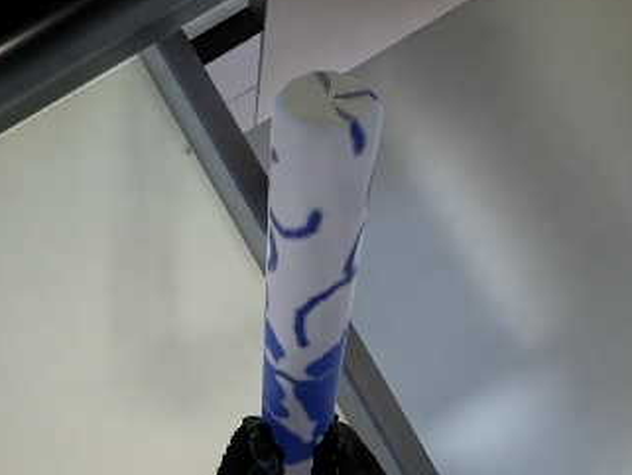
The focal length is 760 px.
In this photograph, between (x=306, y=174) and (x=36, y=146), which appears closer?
(x=306, y=174)

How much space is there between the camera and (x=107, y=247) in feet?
1.306

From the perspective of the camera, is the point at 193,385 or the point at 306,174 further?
the point at 193,385

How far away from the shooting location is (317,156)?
4.7 centimetres

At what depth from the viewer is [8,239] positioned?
39.3 centimetres

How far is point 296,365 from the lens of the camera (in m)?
0.065

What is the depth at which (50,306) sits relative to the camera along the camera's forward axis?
396 mm

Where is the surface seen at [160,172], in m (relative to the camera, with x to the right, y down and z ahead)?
(-0.084, -0.035, 0.400)

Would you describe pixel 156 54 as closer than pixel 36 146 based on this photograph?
Yes

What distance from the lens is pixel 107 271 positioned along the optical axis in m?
0.398

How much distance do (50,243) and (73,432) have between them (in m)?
0.100

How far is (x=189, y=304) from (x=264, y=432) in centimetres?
33.6

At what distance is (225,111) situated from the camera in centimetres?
32.4

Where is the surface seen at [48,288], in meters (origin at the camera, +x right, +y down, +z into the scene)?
(-0.142, 0.027, 0.395)

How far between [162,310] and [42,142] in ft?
0.362

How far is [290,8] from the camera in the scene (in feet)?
1.487

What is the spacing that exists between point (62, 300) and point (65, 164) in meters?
0.072
